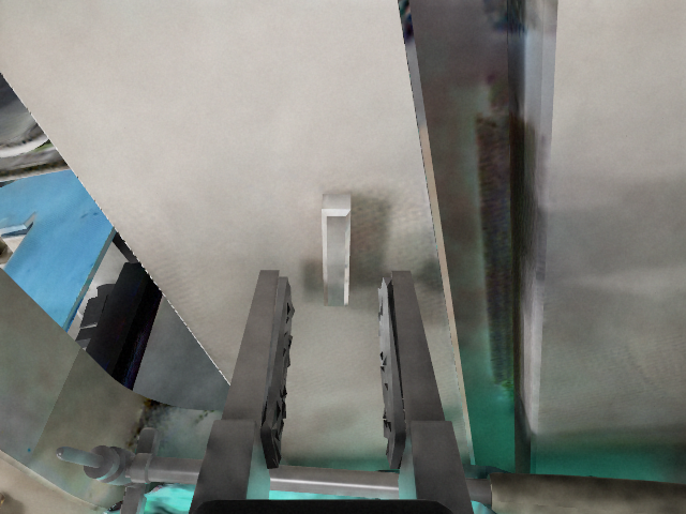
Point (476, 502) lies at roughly 19 centimetres from the camera.
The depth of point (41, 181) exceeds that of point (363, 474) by 94 centimetres.
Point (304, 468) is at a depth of 20 centimetres.
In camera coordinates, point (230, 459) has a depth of 8 centimetres.
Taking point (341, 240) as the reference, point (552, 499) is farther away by 7 centimetres.
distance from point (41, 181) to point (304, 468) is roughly 117 centimetres
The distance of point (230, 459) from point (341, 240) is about 5 centimetres.
